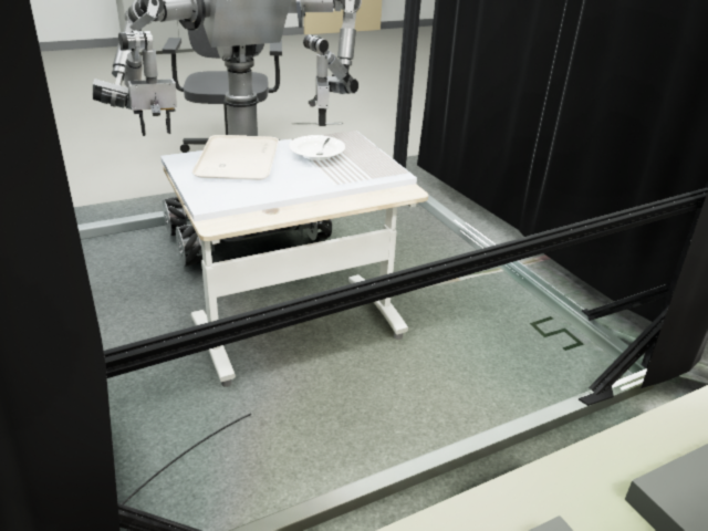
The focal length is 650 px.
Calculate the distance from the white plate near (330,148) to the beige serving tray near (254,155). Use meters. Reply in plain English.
Estimated: 0.29 m.
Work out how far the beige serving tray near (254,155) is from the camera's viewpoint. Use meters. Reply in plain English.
About 2.43 m from the camera.
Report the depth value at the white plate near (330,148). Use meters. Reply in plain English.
Roughly 2.48 m.
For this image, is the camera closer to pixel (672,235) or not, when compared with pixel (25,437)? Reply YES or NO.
NO
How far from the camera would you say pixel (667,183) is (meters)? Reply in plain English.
Around 2.38 m.
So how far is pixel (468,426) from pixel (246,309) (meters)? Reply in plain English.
approx 1.05 m
